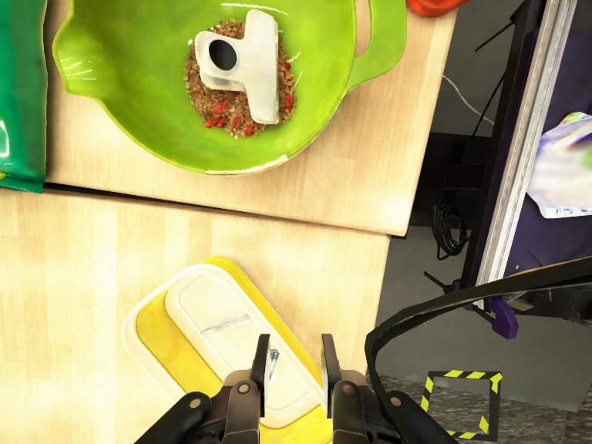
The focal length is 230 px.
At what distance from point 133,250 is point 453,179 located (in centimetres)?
90.1

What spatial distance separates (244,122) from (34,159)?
207 mm

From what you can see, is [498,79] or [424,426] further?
[498,79]

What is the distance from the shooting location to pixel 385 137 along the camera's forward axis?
0.830 ft

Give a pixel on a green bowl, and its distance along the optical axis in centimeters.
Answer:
(115, 52), 18.1 centimeters

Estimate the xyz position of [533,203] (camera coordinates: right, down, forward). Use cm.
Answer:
(45.6, -3.6, 44.7)

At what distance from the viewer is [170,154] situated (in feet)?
0.608

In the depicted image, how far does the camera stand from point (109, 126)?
244mm

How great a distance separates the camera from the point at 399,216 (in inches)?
10.54

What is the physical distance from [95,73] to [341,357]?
1.202 ft

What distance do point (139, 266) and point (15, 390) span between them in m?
0.228

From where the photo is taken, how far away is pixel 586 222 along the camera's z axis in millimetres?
455

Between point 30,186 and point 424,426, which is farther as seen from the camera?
point 30,186

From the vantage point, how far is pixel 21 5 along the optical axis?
19.7cm

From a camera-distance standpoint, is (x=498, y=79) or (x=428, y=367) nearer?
(x=498, y=79)

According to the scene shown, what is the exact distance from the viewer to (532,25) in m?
0.415

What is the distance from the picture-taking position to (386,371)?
1.403 meters

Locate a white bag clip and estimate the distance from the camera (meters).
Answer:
(247, 68), 0.196 meters

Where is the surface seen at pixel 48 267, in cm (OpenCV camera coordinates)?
(-28.1, 5.1, 26.4)
